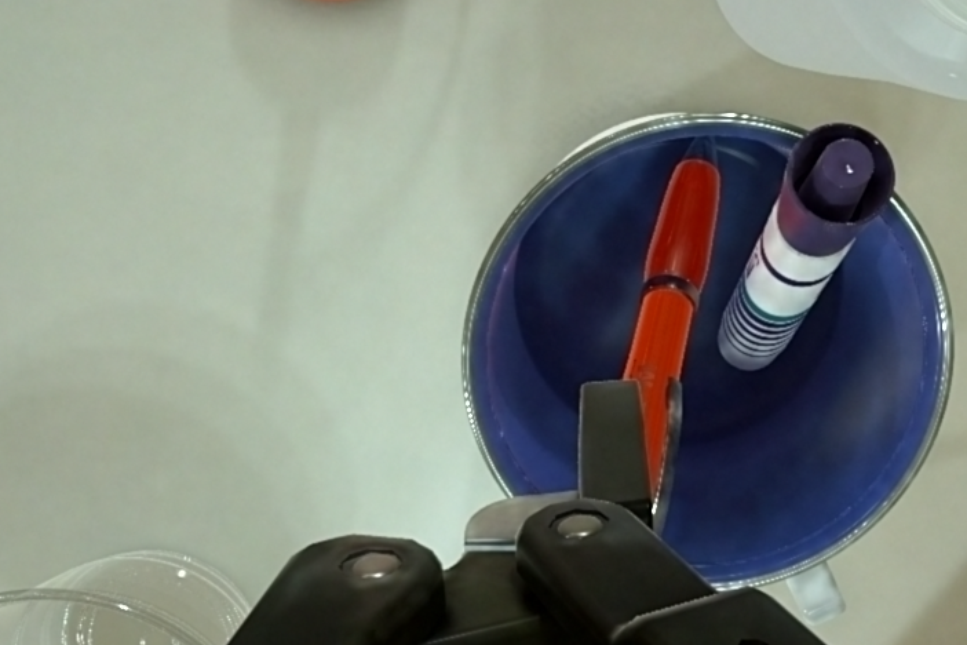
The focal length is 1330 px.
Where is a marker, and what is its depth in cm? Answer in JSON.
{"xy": [780, 292], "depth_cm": 27.4}
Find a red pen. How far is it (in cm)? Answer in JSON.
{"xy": [686, 237], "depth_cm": 30.3}
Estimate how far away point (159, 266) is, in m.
0.339
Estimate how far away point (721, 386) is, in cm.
35.3
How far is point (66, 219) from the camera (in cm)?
33.5
